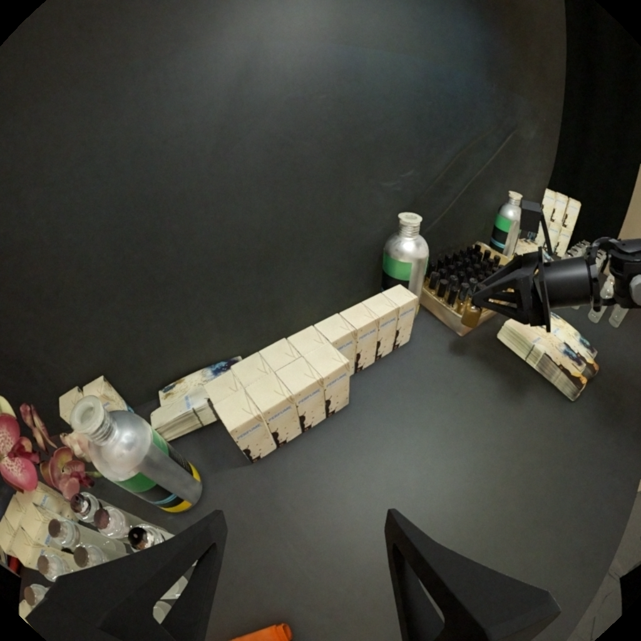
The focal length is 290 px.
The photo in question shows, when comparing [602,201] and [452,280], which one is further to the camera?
[602,201]

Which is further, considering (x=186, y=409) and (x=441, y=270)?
(x=441, y=270)

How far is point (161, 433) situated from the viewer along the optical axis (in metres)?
0.325

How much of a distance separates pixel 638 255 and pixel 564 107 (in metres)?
0.882

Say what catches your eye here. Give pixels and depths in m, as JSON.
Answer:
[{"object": "silver aluminium bottle", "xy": [146, 451], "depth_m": 0.199}, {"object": "pink artificial flowers", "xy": [51, 472], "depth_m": 0.202}]

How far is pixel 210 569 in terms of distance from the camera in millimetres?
74

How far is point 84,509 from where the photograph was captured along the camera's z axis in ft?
0.541

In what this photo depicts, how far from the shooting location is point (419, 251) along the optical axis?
0.395 metres

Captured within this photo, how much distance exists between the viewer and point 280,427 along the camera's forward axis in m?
0.307

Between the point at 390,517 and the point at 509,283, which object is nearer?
the point at 390,517

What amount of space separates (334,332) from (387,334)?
0.094m

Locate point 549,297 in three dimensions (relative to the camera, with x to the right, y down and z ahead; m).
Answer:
(0.258, -0.026, 0.255)

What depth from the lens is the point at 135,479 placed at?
0.620 ft

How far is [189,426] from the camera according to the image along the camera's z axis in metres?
0.340

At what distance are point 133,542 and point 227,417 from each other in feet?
0.510

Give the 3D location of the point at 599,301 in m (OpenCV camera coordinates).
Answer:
(0.305, -0.021, 0.213)

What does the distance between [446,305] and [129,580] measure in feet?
1.665

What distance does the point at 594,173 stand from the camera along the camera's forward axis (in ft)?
1.861
